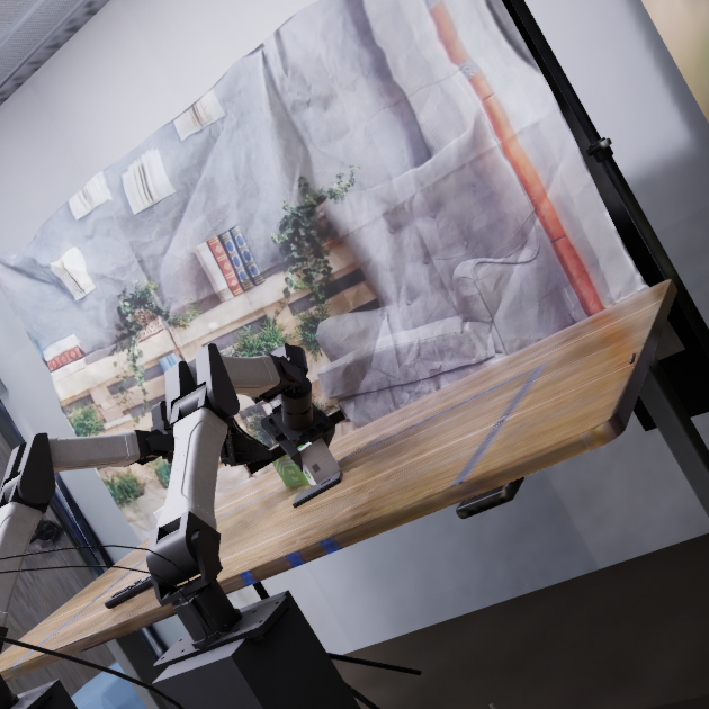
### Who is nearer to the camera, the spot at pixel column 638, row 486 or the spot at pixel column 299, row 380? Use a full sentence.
Between the spot at pixel column 638, row 486 and the spot at pixel column 299, row 380, the one that comes first in depth is the spot at pixel column 299, row 380.

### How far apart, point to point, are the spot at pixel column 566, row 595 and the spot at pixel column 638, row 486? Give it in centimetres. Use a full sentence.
Measured in 3D, the distance from the spot at pixel column 566, row 595 to the spot at pixel column 638, row 486 is 41 cm.

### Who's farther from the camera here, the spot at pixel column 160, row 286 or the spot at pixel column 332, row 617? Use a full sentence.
From the camera's viewpoint, the farther of the spot at pixel column 160, row 286 and the spot at pixel column 332, row 617 is the spot at pixel column 332, row 617.

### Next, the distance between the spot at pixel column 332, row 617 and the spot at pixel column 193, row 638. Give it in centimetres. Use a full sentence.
Taking depth into account, the spot at pixel column 332, row 617 and the spot at pixel column 193, row 638 are 226 cm apart.

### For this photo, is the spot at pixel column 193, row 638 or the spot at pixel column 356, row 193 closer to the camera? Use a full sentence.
Comparing the spot at pixel column 193, row 638 and the spot at pixel column 356, row 193, the smaller distance from the camera belongs to the spot at pixel column 193, row 638.

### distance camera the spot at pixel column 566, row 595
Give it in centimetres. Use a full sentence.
The depth of the spot at pixel column 566, row 595 is 270 cm.

